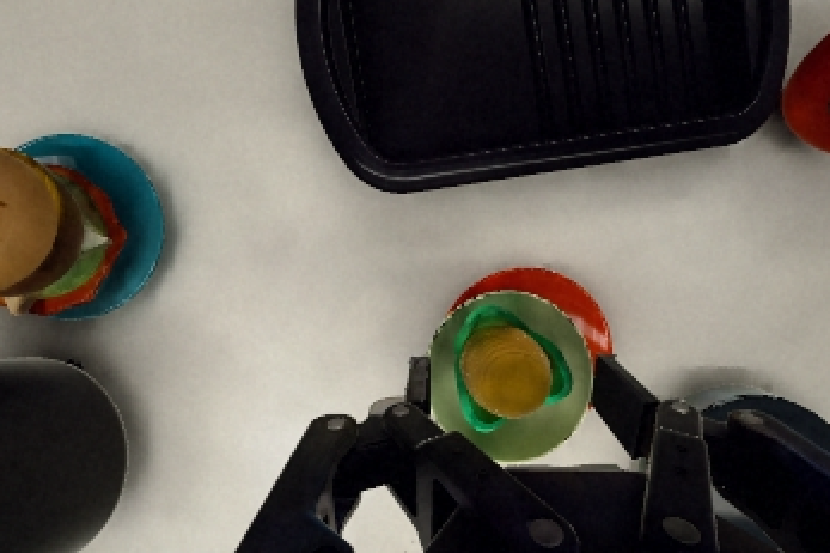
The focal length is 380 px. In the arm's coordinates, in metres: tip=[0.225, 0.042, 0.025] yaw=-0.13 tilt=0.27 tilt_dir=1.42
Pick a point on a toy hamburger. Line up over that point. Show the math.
Toy hamburger: at (49, 238)
Going straight down, the gripper lands at: (492, 354)
Error right in the image ≈ -0.202 m
Error up in the image ≈ 0.060 m
Image right, in the arm's axes = (cos(yaw), sin(yaw)) = (cos(-0.13), sin(-0.13)) = (0.992, -0.130)
Image up, in the arm's axes = (-sin(yaw), cos(yaw)) = (0.130, 0.992)
Move = error right * image right + error up * image up = -0.202 * (0.992, -0.130) + 0.060 * (0.130, 0.992) = (-0.193, 0.086) m
New position = tip + move = (0.225, 0.042) + (-0.193, 0.086) = (0.032, 0.128) m
Length of the move = sqrt((-0.193)^2 + 0.086^2) = 0.211 m
Lined up already (within 0.02 m)? 0.211 >= 0.02, so no
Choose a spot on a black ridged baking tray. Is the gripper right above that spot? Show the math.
Black ridged baking tray: at (670, 25)
Going straight down, the gripper lands at: (492, 354)
Error right in the image ≈ 0.108 m
Error up in the image ≈ 0.194 m
Image right, in the arm's axes = (cos(yaw), sin(yaw)) = (cos(-0.13), sin(-0.13)) = (0.992, -0.130)
Image up, in the arm's axes = (-sin(yaw), cos(yaw)) = (0.130, 0.992)
Move = error right * image right + error up * image up = 0.108 * (0.992, -0.130) + 0.194 * (0.130, 0.992) = (0.132, 0.178) m
New position = tip + move = (0.225, 0.042) + (0.132, 0.178) = (0.357, 0.220) m
Length of the move = sqrt(0.132^2 + 0.178^2) = 0.222 m
Lined up (within 0.02 m)? 0.222 >= 0.02, so no
